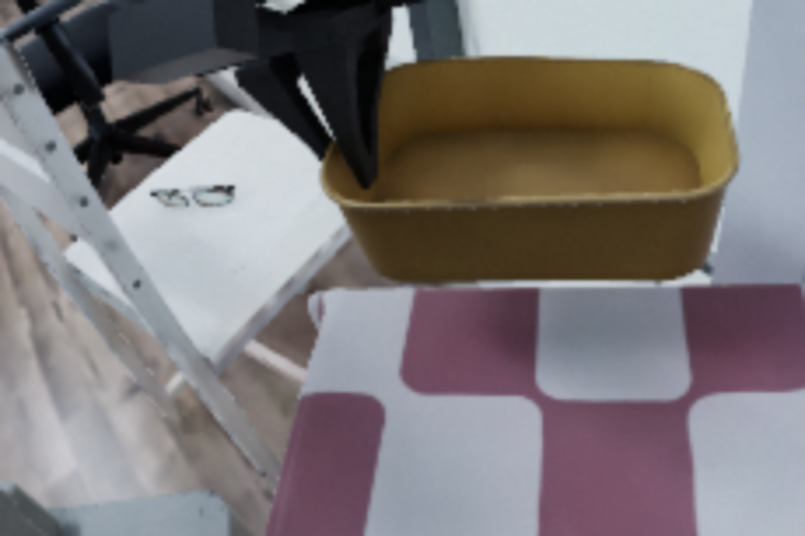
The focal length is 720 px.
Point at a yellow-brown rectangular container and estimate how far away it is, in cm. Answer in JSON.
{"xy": [467, 166], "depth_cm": 34.4}
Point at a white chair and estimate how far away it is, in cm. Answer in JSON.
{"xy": [124, 250], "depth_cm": 65.9}
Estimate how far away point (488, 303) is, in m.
0.369
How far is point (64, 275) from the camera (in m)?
0.943
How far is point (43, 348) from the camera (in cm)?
141.4
